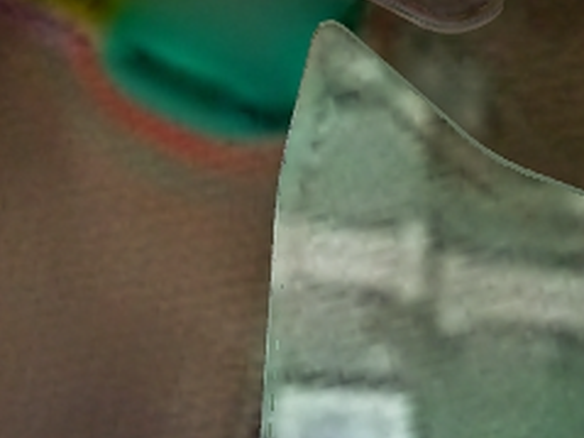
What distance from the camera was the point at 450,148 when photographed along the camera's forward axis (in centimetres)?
14.1

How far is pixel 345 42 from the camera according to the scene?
5.60 inches

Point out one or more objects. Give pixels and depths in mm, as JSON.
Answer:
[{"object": "green circuit board", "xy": [448, 419], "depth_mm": 141}]

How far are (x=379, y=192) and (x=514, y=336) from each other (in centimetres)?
1.8

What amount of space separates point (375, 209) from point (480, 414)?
0.84 inches

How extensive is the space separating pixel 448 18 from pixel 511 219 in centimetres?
2.0

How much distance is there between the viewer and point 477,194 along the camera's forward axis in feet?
0.462

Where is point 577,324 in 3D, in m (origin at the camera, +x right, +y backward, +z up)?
(0.026, -0.140, -0.010)

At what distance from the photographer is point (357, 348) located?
0.465 ft

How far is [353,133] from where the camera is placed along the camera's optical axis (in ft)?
0.466

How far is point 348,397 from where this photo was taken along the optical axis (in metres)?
0.142

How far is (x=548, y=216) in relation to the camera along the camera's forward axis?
140mm

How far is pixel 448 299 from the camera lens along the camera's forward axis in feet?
0.462

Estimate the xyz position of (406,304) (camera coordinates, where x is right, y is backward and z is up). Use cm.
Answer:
(1.1, -14.1, -0.8)

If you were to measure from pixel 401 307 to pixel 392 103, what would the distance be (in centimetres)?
1.9
